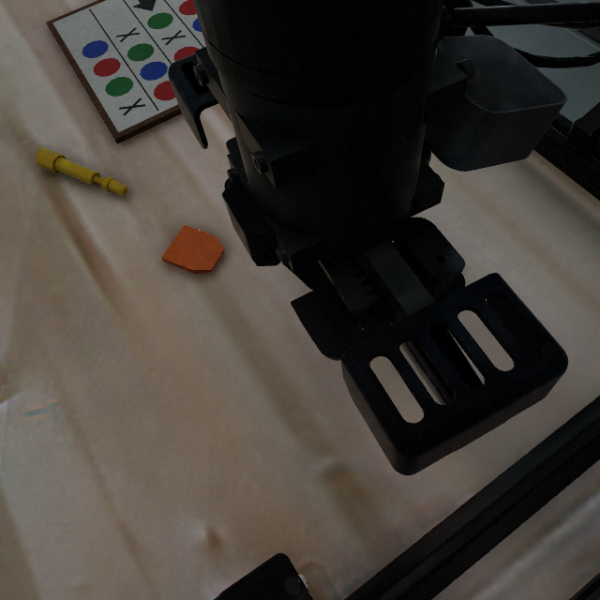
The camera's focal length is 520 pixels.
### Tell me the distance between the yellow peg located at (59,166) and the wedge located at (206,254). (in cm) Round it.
The distance separating the yellow peg located at (59,166) and the wedge located at (206,254) is roughly 14 cm.

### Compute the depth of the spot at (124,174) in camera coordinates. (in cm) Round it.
In camera coordinates, the spot at (124,174) has a depth of 37 cm.

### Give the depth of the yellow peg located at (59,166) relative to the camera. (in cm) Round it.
The range from the camera to the yellow peg located at (59,166) is 37 cm.

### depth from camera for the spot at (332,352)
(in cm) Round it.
Looking through the camera, the spot at (332,352) is about 18 cm away.

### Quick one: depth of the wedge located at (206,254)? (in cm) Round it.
The wedge located at (206,254) is at a depth of 33 cm.

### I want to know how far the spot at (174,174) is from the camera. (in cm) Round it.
The spot at (174,174) appears at a camera distance of 37 cm.

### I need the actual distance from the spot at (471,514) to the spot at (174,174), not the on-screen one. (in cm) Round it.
The direct distance between the spot at (471,514) and the spot at (174,174) works out to 28 cm.

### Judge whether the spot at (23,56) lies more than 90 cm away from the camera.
Nope

